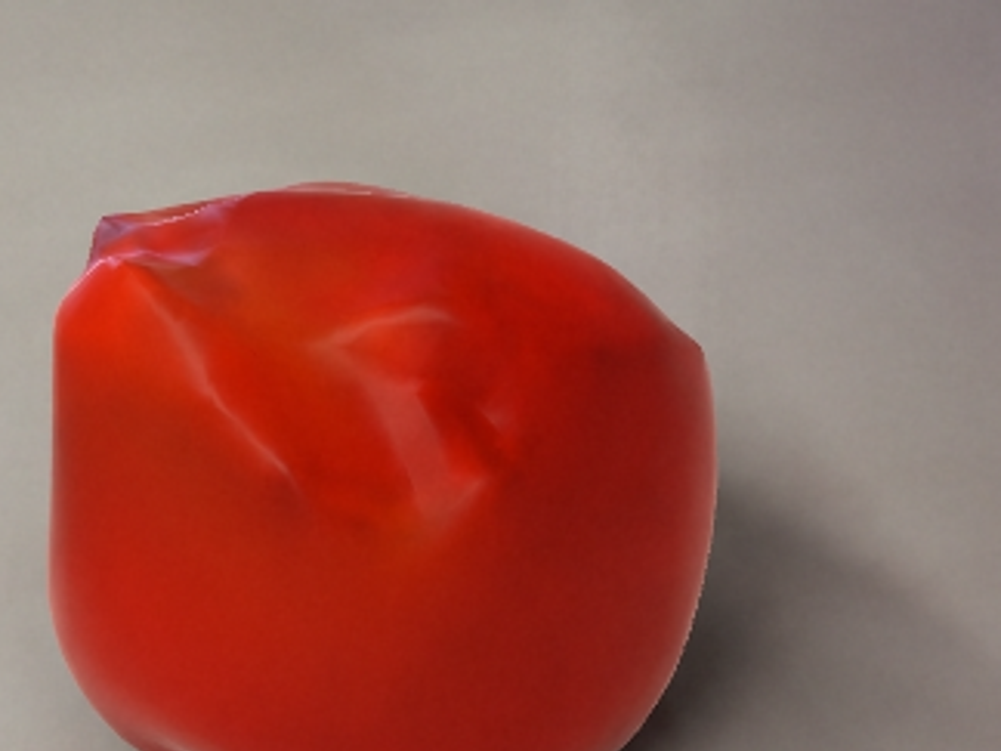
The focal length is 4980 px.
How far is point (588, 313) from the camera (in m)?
0.417
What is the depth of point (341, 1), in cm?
55.5
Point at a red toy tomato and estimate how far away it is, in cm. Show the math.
Location: (446, 554)
Edge pixels: (49, 491), (713, 510)
Apparent size = sqrt((713 - 49)^2 + (510 - 491)^2) = 664 px
Real size ≈ 5.7 cm
Depth = focal length * real size / apparent size = 4980 * 5.7 / 664 = 42.8 cm
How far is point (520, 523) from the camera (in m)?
0.413
